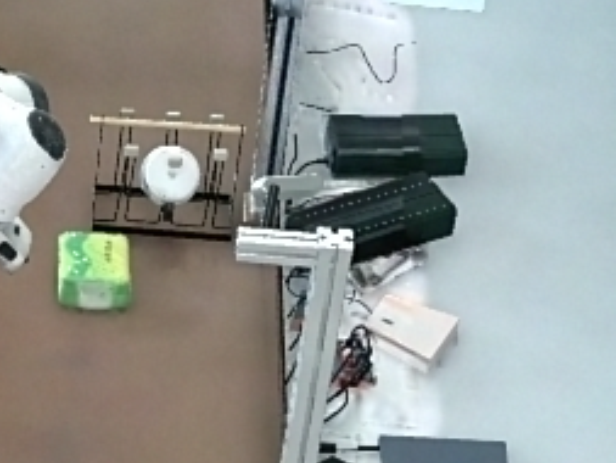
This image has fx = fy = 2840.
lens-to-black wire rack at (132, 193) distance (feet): 15.4
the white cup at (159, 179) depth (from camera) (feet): 14.7
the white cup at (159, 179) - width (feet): 0.3
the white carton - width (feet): 0.4
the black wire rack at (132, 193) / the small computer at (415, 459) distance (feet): 2.6
